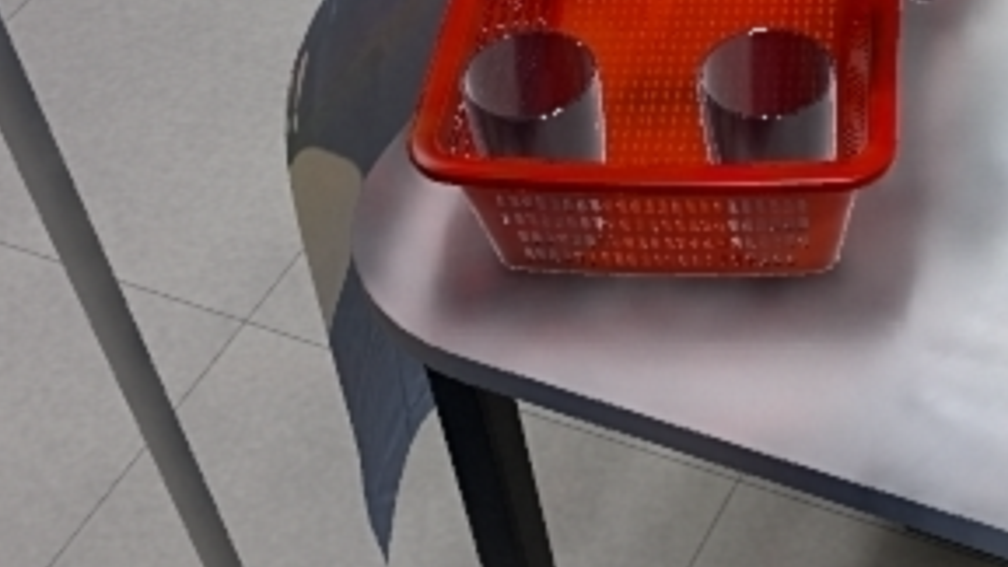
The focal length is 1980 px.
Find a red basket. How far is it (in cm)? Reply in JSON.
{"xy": [670, 19], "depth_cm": 131.2}
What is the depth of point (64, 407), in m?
2.130
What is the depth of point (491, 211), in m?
1.124
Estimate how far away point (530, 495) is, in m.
1.353
